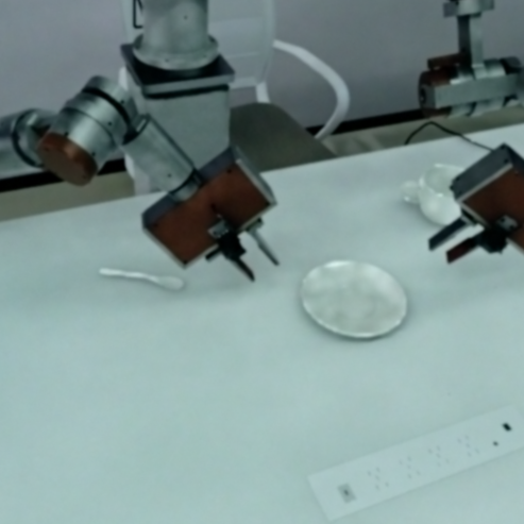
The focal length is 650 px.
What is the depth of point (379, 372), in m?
0.846
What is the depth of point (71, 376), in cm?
81.2
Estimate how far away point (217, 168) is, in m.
0.785
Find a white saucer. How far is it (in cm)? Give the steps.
Location: (339, 283)
Opposite edges: (302, 285), (405, 311)
Apparent span = √((405 - 302)² + (311 - 285)²) = 106 px
Physical span ≈ 14.9 cm
Depth = focal length · physical span / apparent span = 650 · 14.9 / 106 = 91.4 cm
